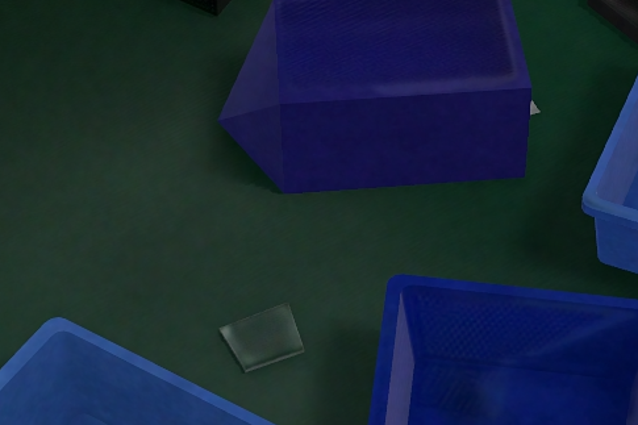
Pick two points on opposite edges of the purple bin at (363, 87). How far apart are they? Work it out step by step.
Physical size ≈ 15.9 cm
Edges: (223, 106), (528, 73)
Size in the image = √((528 - 223)² + (106 - 73)²) = 307 px
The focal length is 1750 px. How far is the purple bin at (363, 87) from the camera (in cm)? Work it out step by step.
Distance from the camera = focal length · physical size / size in the image = 1750 · 15.9 / 307 = 90.6 cm
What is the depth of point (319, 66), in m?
0.843
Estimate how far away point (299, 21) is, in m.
0.871
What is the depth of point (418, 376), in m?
0.781
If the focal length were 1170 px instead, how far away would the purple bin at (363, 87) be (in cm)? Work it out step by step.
Distance from the camera = focal length · physical size / size in the image = 1170 · 15.9 / 307 = 60.6 cm
